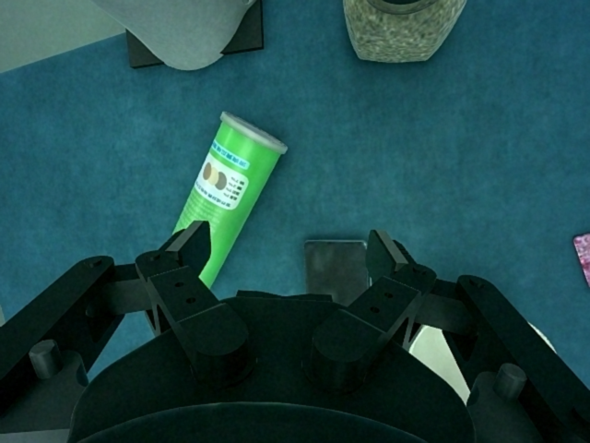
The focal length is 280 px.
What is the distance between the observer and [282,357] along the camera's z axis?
0.067 metres

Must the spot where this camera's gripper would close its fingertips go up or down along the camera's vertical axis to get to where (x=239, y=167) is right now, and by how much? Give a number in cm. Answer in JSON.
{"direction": "up", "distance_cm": 5.9}

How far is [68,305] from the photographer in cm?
7.8

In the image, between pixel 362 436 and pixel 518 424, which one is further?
pixel 518 424

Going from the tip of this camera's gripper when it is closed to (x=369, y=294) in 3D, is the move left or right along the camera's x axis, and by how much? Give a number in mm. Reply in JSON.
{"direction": "right", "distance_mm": 25}

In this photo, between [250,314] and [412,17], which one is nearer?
[250,314]

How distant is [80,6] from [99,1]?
1402 millimetres

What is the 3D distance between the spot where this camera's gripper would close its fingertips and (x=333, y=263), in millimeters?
163

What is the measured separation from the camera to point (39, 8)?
1.223m

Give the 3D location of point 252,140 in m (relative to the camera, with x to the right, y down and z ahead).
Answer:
(-0.038, -0.072, 0.251)

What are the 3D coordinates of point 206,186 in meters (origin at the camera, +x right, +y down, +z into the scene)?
(-0.086, -0.033, 0.269)

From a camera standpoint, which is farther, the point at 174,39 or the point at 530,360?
the point at 174,39

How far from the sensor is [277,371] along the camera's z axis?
0.208 feet

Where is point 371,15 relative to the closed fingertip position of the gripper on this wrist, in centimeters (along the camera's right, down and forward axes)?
(6.0, -16.2, 5.1)

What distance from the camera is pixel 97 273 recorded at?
9.3cm

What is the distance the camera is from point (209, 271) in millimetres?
306

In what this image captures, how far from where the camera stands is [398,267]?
11.4 cm

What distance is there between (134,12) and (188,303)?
274 mm

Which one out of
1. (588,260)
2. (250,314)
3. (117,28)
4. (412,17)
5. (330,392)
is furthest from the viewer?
(117,28)

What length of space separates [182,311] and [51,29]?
70.00 inches

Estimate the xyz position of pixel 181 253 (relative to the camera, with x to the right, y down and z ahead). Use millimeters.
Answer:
(-46, 13, 112)

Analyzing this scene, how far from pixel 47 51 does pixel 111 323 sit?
1744mm

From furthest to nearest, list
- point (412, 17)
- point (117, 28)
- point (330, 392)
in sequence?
point (117, 28), point (412, 17), point (330, 392)

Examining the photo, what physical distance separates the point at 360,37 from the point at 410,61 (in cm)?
6.3

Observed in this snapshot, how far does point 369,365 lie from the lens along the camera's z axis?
0.064 meters

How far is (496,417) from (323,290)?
256 mm

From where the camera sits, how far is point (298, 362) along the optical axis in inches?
2.59
